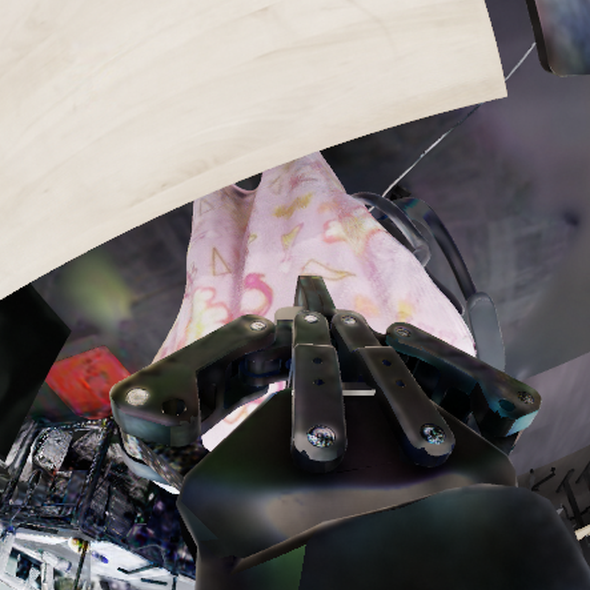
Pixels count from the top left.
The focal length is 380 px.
The camera is separated from point <231, 501> by 0.064 m.
Depth-wise, of point <448, 406> and point <221, 104>, the nearer is point <448, 406>.
From the lens, point <259, 57> is about 0.298 m away.
Point <27, 213> is at a depth of 0.368 m.
The distance separating point <221, 104> and point <448, 406> is roughly 0.322 m.
From the lens, point <85, 68> is about 0.283 m away.
The distance between the lens and point <3, 342> is 1.192 m.
